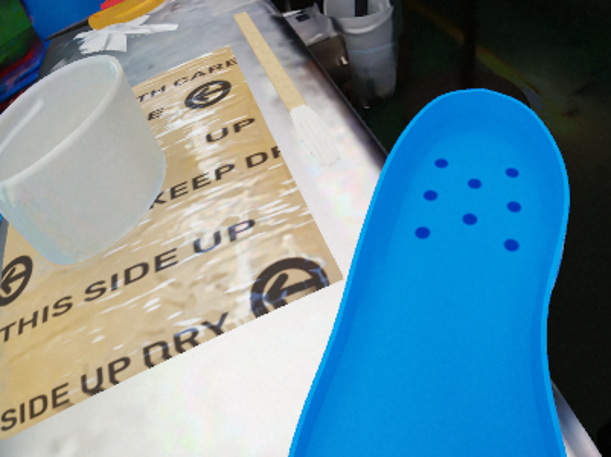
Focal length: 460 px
Prompt: What distance is the translucent plastic cup at <69, 201> from the camera at? Tell me briefly.
Response: Its depth is about 193 mm.

Prompt: What depth would a depth sensor at the camera report for the white rags at <108, 35>? Tell me briefly.
Response: Close to 387 mm.

Prompt: How far does the camera sit from the spot at pixel <81, 302>? Tell me briefly.
Response: It's roughly 204 mm from the lens.

Prompt: Is the brown cardboard sheet at <230, 195> at a shallower depth than the wooden brush at <290, 95>?
Response: yep

Prompt: Pick the farther one: the blue shoe sole at <471, 207> or the spot at pixel <69, 78>. Tell me briefly.
Response: the spot at pixel <69, 78>

Prompt: What is the depth value of the spot at pixel <215, 207>? Tell me briefly.
Response: Close to 219 mm.

Prompt: How far from the camera would you say the spot at pixel <43, 238> is? Tell me briefly.
Response: Around 204 mm.

Prompt: Distance of the spot at pixel <119, 148> from the lens? Tell me briefly.
Response: Roughly 203 mm.

